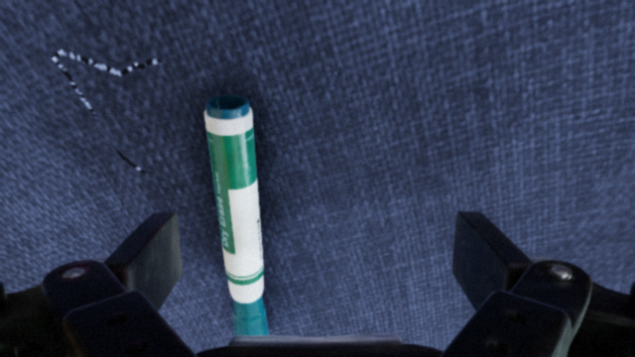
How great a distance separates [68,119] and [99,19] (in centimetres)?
4.5

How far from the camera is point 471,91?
0.161m

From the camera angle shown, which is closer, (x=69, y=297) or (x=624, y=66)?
(x=69, y=297)

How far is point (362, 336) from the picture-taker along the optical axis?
75mm

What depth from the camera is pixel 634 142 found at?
171 mm

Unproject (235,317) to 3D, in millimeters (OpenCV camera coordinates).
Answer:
(-40, 68, 209)

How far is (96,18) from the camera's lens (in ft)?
0.492

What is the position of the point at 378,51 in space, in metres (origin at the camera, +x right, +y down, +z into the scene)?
(0.022, -0.046, 0.154)

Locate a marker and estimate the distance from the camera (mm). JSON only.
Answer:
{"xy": [236, 125], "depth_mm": 152}

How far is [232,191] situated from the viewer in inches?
6.54

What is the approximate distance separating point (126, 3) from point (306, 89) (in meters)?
0.069

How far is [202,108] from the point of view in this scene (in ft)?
0.549

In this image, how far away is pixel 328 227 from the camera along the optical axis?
0.647ft

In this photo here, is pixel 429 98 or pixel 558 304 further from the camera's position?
pixel 429 98

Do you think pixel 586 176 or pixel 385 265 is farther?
pixel 385 265

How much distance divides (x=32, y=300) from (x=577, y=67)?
0.590ft

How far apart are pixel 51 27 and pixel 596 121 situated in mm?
206

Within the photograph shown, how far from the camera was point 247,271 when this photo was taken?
0.620 feet
